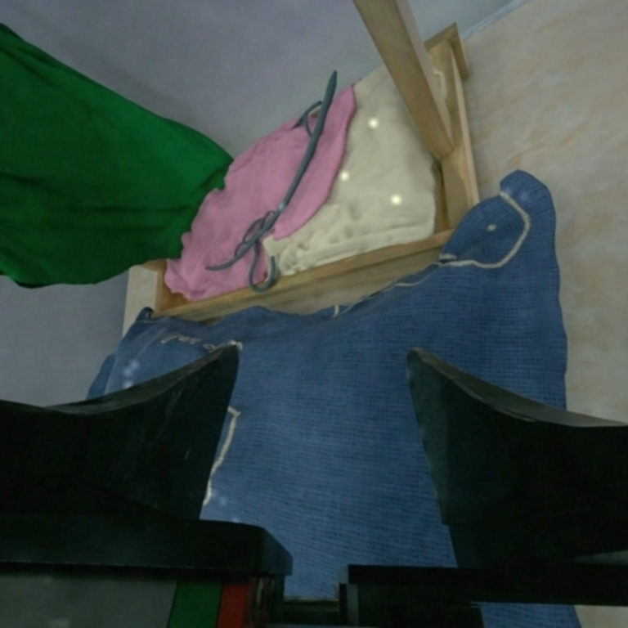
**Tell me the distance from the viewpoint to the teal plastic clothes hanger at pixel [325, 103]. (in mm)**
Around 371 mm

**What advance is still needed to bring the fingertips level with the spot at [55, 266] in mm?**
Around 177 mm

**Moving forward 42 mm along where it's aimed, does the hand stay short of the spot at [459, 261]? Return a boolean.**
True

**My fingers vs the spot at [459, 261]: how far apart, left to right in mm?**
Right 97 mm

**fingertips to the spot at [542, 110], forward component along the gripper's axis only in mm?**
Around 282 mm

